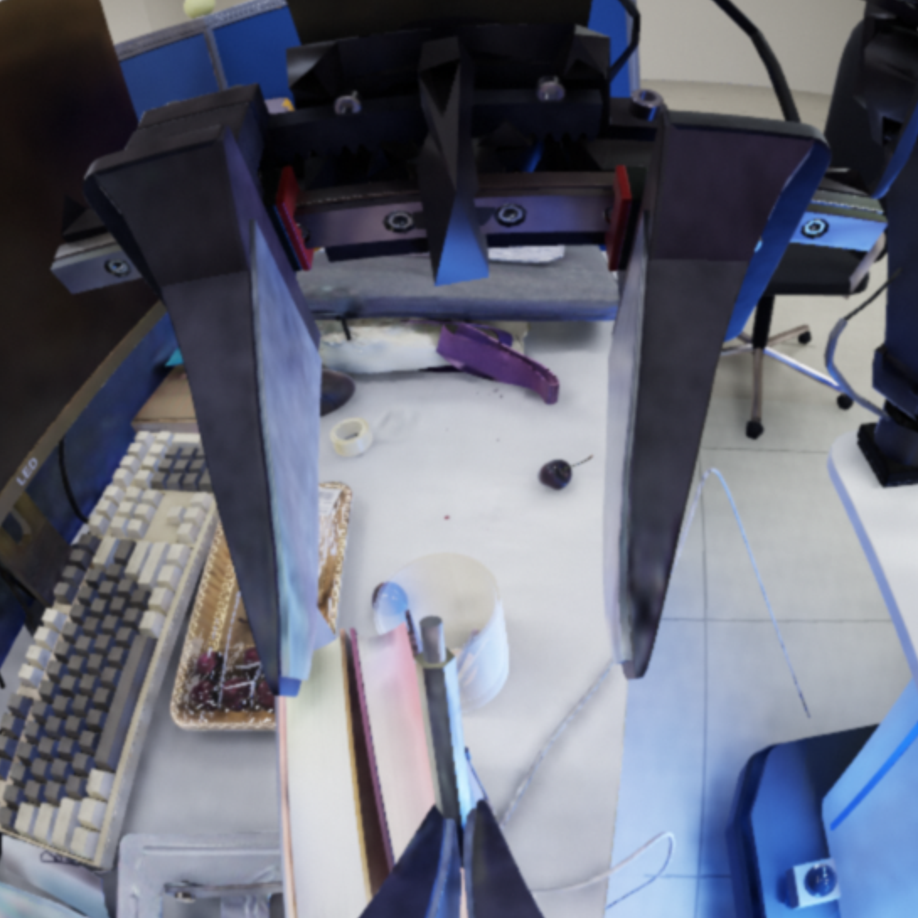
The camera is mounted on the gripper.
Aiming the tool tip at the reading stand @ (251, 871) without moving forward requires 14.7 centimetres left and 24.1 centimetres down.
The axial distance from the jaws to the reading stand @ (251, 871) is 15.8 centimetres.
